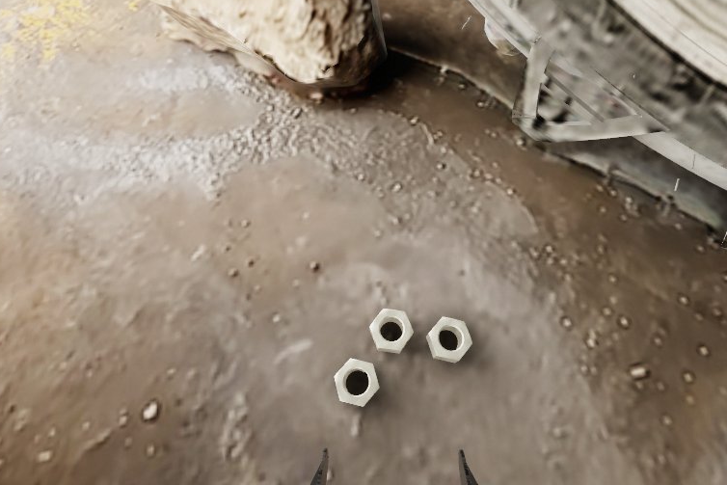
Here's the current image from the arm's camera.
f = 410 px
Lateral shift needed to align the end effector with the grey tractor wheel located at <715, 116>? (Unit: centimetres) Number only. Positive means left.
-14.9

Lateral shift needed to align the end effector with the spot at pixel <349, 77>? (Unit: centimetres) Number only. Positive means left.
2.7

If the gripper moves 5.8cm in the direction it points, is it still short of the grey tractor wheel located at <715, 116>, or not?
Yes

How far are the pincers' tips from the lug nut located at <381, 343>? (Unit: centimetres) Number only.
10.7

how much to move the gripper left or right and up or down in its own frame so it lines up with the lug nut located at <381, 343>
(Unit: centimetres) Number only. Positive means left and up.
(0.5, -4.4)

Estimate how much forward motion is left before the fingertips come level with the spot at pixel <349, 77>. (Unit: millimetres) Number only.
214

